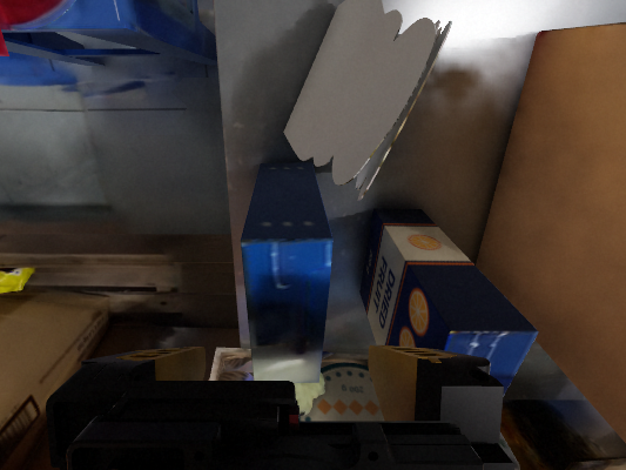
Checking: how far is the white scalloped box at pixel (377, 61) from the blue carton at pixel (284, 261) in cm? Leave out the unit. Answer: 12.0
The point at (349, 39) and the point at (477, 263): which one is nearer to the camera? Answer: point at (349, 39)
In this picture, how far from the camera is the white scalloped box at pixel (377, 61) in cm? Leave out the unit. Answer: 17.3
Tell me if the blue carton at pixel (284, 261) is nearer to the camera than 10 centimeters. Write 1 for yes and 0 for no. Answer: 0
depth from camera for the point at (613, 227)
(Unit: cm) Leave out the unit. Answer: 20.9
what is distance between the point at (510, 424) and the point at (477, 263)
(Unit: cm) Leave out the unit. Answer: 33.0
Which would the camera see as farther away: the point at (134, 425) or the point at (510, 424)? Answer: point at (510, 424)
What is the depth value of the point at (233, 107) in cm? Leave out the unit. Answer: 26.6
